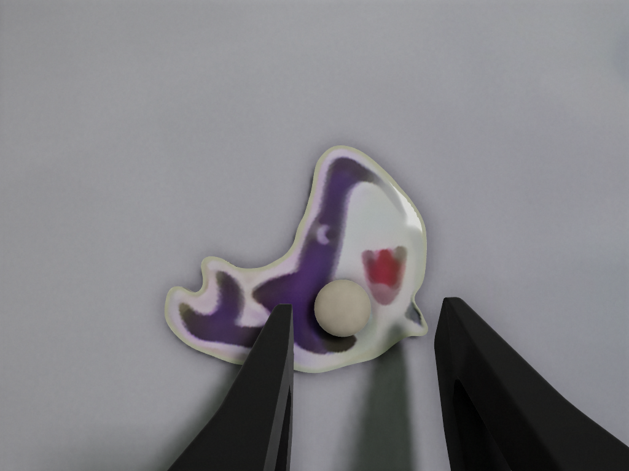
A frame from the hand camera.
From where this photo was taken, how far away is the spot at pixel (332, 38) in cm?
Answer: 13.5 cm
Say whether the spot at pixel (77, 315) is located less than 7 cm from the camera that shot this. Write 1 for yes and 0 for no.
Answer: 0
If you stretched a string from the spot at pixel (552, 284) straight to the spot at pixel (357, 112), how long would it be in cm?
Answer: 6.5 cm
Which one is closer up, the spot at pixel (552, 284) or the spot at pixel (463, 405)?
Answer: the spot at pixel (463, 405)
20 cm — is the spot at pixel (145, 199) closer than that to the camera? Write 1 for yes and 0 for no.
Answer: 1
